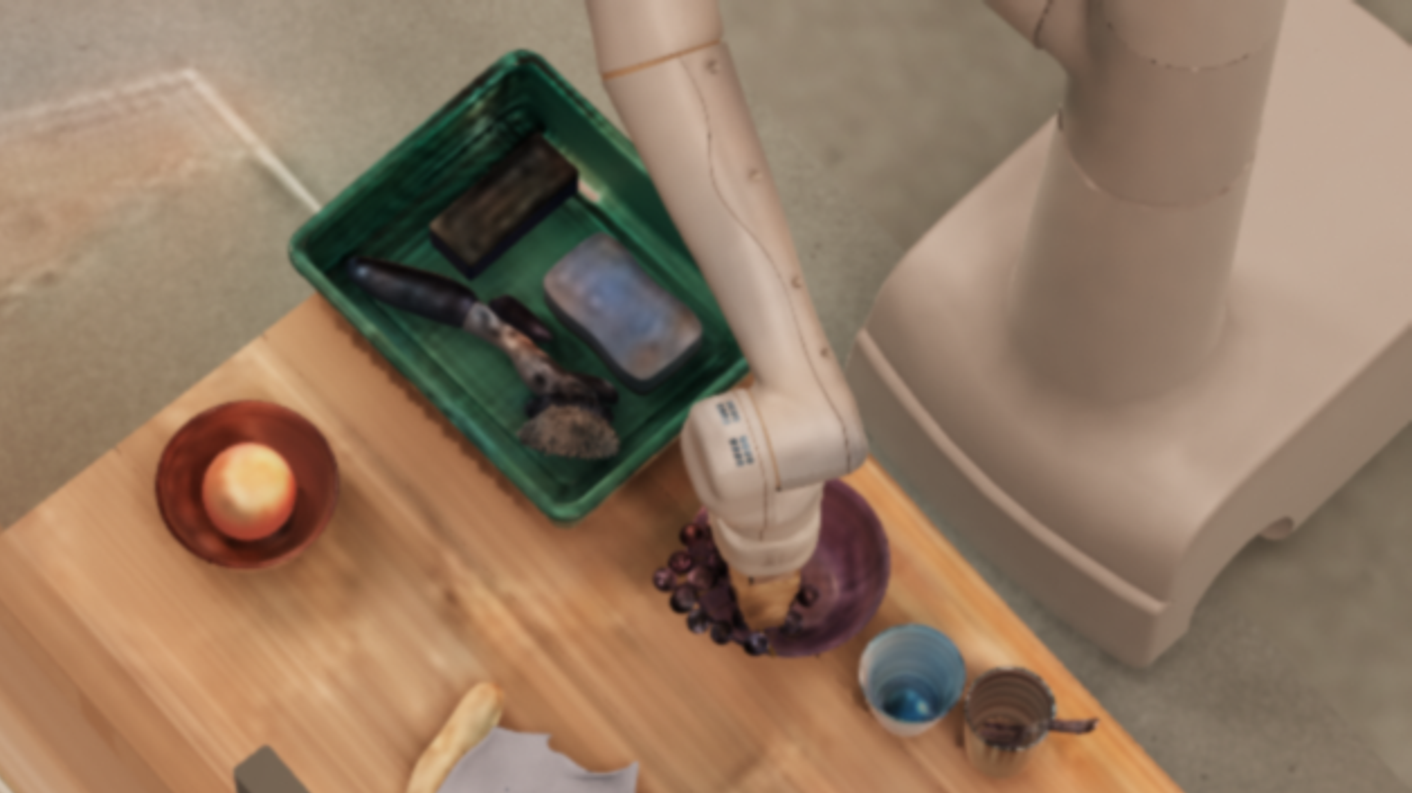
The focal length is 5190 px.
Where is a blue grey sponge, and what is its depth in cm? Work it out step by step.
Position in the image: (623, 295)
Endpoints: (565, 256), (679, 370)
Size in the image = sqrt((679 - 565)**2 + (370 - 256)**2) = 161 px
Physical size ~ 12.9 cm
Distance = focal length * physical size / size in the image = 5190 * 12.9 / 161 = 415.8 cm
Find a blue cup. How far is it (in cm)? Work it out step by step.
Position in the image: (911, 693)
Endpoints: (872, 713), (948, 637)
Size in the image = sqrt((948 - 872)**2 + (713 - 637)**2) = 107 px
Physical size ~ 8.7 cm
Distance = focal length * physical size / size in the image = 5190 * 8.7 / 107 = 422.0 cm
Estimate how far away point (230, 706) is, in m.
4.046
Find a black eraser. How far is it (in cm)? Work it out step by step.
Position in the image: (513, 214)
Endpoints: (445, 256), (563, 155)
Size in the image = sqrt((563 - 445)**2 + (256 - 155)**2) = 155 px
Physical size ~ 12.6 cm
Distance = focal length * physical size / size in the image = 5190 * 12.6 / 155 = 421.9 cm
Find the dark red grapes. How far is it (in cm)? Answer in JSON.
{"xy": [686, 596], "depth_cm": 395.3}
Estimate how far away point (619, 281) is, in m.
4.121
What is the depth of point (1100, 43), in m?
3.814
